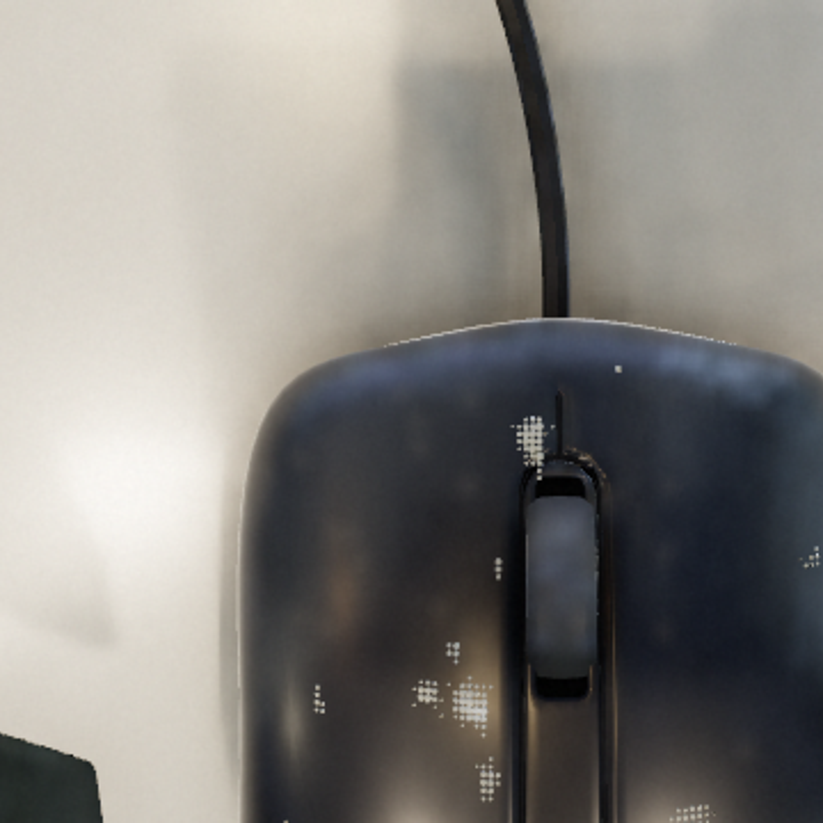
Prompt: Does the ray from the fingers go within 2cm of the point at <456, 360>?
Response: no

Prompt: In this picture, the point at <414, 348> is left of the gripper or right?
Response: left

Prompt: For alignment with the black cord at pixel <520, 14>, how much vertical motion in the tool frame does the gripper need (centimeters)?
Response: up: 6.6

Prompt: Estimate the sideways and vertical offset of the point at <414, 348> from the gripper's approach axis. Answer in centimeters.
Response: left: 1.5 and up: 3.4

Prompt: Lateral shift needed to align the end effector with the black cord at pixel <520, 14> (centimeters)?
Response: left: 0.5

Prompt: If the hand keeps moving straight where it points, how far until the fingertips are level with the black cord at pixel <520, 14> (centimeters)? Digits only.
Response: 2.1

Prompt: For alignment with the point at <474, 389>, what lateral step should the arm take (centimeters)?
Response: left: 0.9

